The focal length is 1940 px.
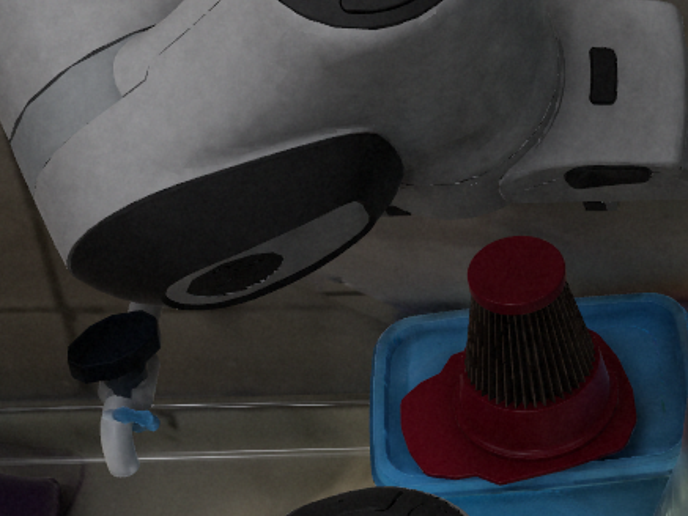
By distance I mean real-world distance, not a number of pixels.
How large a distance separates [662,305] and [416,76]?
47.2 centimetres

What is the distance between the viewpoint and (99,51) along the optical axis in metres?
0.61

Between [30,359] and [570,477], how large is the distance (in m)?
0.33

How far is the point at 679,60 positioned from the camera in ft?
2.28

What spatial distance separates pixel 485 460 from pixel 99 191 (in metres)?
0.42

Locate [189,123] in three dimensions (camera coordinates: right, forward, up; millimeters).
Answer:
(-46, 586, 40)

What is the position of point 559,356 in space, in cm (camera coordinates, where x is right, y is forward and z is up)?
(10.4, 93.7, -4.8)

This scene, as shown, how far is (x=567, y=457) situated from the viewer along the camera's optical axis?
96.1cm

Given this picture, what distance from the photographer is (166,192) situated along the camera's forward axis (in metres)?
0.59

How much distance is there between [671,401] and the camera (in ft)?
3.23

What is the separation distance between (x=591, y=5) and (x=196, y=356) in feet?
1.54

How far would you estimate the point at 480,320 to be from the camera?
93.4 centimetres

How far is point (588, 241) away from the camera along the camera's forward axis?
102.1cm

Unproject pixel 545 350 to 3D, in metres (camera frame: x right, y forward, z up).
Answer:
(0.097, 0.935, -0.045)

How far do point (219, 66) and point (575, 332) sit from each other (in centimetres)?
40.5

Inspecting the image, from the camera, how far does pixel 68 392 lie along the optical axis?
3.733ft

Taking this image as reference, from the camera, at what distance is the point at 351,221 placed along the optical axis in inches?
24.67

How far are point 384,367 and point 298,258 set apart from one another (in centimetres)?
39.9
